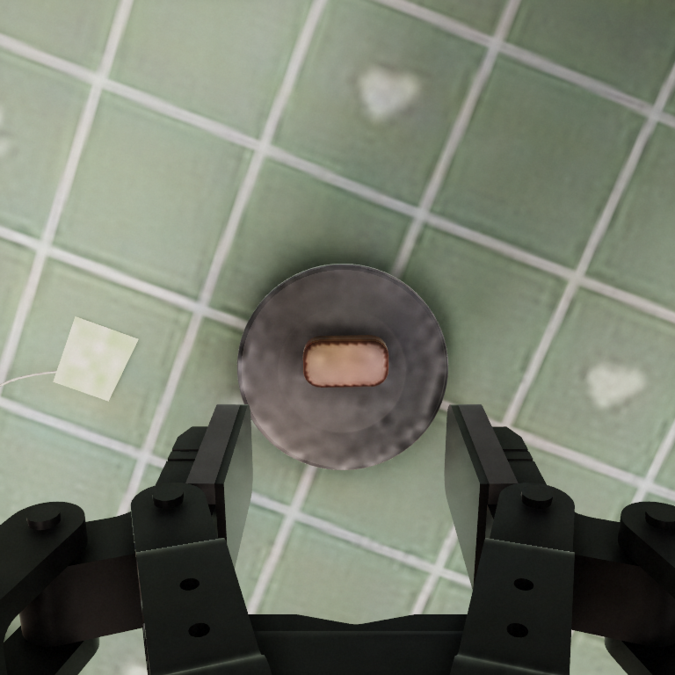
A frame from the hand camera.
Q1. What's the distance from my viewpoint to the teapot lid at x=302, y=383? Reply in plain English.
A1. From the viewpoint of this photo, the teapot lid at x=302, y=383 is 9 in away.

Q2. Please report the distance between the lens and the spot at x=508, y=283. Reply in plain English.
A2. Looking through the camera, the spot at x=508, y=283 is about 9 in away.

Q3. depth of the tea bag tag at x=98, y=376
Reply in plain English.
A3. The tea bag tag at x=98, y=376 lies at roughly 9 in from the camera.

